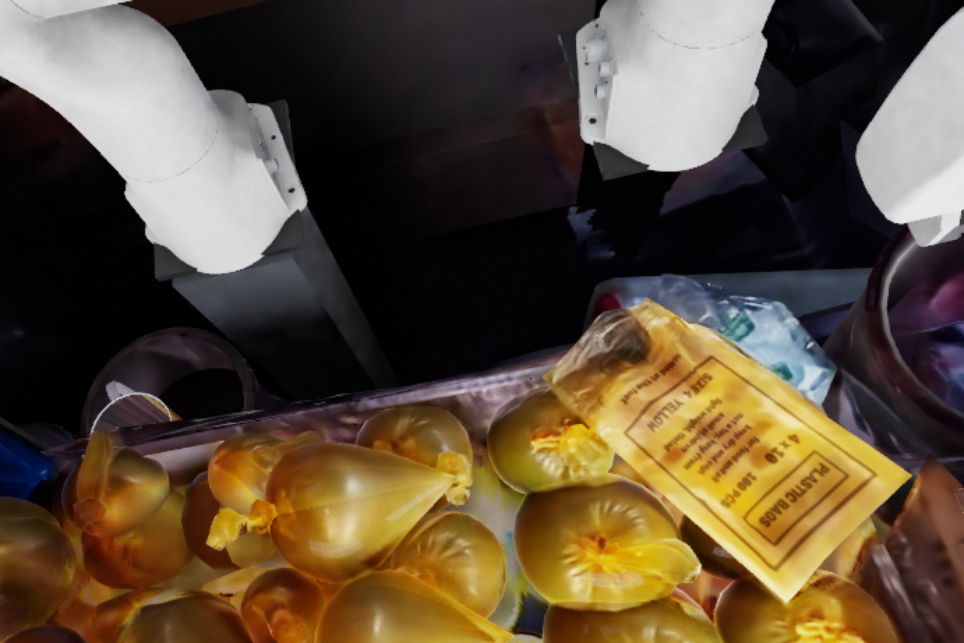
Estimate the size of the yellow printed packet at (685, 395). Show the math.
Actual span ≈ 26.1 cm
Opposite edges: (596, 318), (846, 536)
Span in the image = √((846 - 596)² + (536 - 318)²) = 332 px
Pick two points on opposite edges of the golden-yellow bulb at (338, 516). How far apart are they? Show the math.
Actual span ≈ 11.8 cm
Opposite edges: (334, 584), (344, 443)
Span in the image = √((344 - 334)² + (584 - 443)²) = 141 px
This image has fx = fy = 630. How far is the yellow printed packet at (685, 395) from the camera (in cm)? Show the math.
Distance from the camera = focal length · actual span / span in the image = 630 · 26.1 / 332 = 49.5 cm
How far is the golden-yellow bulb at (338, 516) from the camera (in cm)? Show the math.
Distance from the camera = focal length · actual span / span in the image = 630 · 11.8 / 141 = 52.7 cm
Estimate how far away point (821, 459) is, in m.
0.511
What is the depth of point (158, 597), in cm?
52.4
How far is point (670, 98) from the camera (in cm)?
59.1
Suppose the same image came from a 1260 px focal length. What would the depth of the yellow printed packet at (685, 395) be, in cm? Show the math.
Distance from the camera = focal length · actual span / span in the image = 1260 · 26.1 / 332 = 99.1 cm
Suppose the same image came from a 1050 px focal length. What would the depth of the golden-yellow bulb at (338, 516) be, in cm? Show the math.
Distance from the camera = focal length · actual span / span in the image = 1050 · 11.8 / 141 = 87.9 cm
